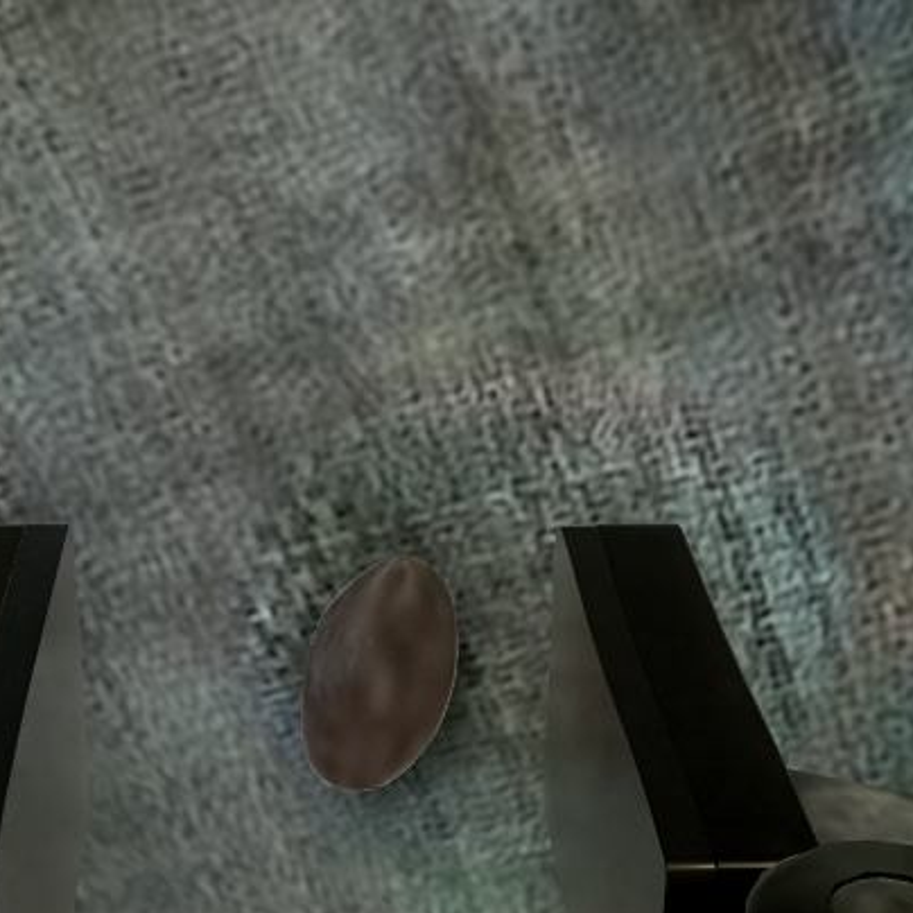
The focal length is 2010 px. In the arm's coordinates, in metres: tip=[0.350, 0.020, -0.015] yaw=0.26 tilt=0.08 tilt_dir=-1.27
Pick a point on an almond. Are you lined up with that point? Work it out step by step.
Almond: at (362, 647)
Where the gripper would land: (310, 552)
Error right in the image: about 0.003 m
Error up in the image: about -0.003 m
Image right, in the arm's axes = (cos(yaw), sin(yaw)) = (cos(0.26), sin(0.26)) = (0.966, 0.257)
Image up, in the arm's axes = (-sin(yaw), cos(yaw)) = (-0.257, 0.966)
Move = error right * image right + error up * image up = 0.003 * (0.966, 0.257) + (-0.003) * (-0.257, 0.966) = (0.004, -0.002) m
Goal = tip + move = (0.350, 0.020) + (0.004, -0.002) = (0.354, 0.018) m
Length of the move = sqrt(0.004^2 + (-0.002)^2) = 0.004 m
Lined up (within 0.02 m)? 0.004 < 0.02, so yes
